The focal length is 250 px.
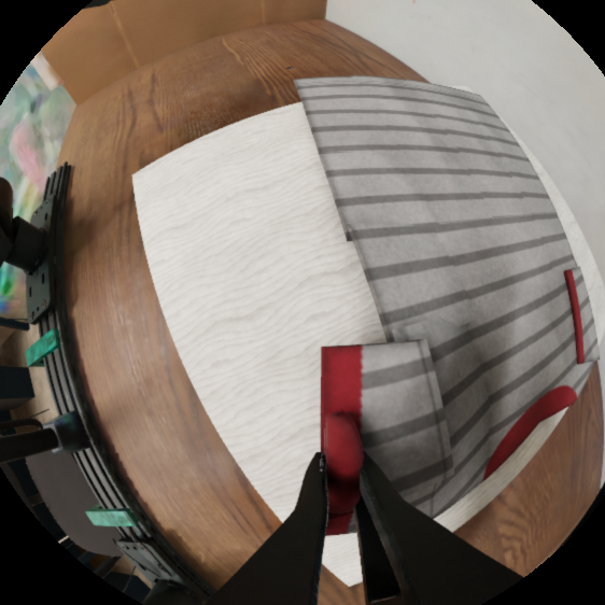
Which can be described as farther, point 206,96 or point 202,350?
point 206,96

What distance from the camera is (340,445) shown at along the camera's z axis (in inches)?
2.99

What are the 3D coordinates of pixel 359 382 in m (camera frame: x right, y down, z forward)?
(0.024, 0.034, 0.100)

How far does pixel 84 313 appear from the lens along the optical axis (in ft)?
0.756

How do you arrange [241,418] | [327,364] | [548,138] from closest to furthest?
[327,364], [241,418], [548,138]

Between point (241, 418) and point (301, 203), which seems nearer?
point (241, 418)

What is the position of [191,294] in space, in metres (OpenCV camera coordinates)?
(-0.071, -0.004, 0.148)

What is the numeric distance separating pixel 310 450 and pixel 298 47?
68.4cm

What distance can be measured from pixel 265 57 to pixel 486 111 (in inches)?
17.17

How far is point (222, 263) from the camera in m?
0.152

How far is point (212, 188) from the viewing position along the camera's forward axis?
163mm

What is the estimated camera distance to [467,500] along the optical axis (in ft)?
0.396

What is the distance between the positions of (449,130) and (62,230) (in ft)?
1.757

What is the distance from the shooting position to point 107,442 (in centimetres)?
20.3

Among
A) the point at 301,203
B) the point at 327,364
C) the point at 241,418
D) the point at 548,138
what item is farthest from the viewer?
the point at 548,138

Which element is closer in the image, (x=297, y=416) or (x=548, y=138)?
(x=297, y=416)

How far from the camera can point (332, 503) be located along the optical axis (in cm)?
7.0

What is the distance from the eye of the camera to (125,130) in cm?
28.9

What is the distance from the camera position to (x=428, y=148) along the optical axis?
17.1cm

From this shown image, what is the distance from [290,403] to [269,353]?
0.032 metres

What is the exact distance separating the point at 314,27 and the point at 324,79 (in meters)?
0.549

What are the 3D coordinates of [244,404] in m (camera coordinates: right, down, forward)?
(-0.034, 0.061, 0.137)

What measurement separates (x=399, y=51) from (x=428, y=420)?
0.684 m
